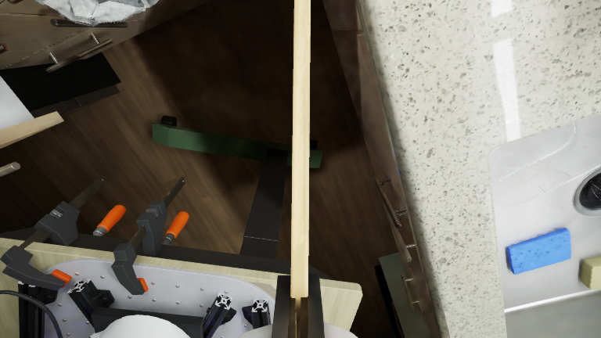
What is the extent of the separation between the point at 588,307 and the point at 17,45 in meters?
1.32

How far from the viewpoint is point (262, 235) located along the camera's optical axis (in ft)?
2.17

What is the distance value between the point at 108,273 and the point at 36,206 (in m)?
1.34

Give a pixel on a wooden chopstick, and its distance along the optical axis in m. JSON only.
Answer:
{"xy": [303, 88], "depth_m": 0.106}

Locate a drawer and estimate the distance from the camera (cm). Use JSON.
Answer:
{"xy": [84, 42], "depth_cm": 77.8}

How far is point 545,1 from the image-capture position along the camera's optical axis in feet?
0.84

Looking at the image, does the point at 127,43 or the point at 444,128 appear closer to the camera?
the point at 444,128

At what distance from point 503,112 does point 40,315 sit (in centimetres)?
75.8

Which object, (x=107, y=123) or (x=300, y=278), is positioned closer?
(x=300, y=278)

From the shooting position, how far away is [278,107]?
116.9 cm

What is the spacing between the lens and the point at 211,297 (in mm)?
485

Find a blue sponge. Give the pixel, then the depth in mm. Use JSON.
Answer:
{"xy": [523, 262], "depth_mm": 586}

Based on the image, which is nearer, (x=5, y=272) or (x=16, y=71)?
(x=5, y=272)

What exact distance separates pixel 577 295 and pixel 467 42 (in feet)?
2.32

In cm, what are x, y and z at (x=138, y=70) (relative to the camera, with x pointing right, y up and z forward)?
(-62.4, 37.9, 110.7)

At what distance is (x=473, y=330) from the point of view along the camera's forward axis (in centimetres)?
46.2

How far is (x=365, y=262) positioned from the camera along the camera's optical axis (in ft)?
5.06

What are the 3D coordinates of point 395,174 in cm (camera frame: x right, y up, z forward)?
(20.0, -1.1, 60.2)

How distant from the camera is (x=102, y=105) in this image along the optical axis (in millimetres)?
1168

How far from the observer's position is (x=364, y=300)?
65.98 inches
